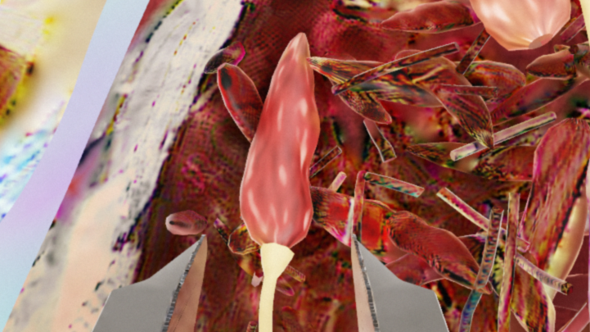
From the lens, the dried red chili at [275, 207] is about 8 in away.
The estimated depth of the spot at [421, 264] from the camera is 8 in.
From where the picture was taken, the spot at [458, 110] is about 8 in away.
The spot at [403, 293] sits 4 in from the camera.
The Euclidean distance from the dried red chili at [275, 207] to the spot at [421, 264] measures 2 in.
The spot at [458, 110] and the spot at [574, 214] are 2 in apart.
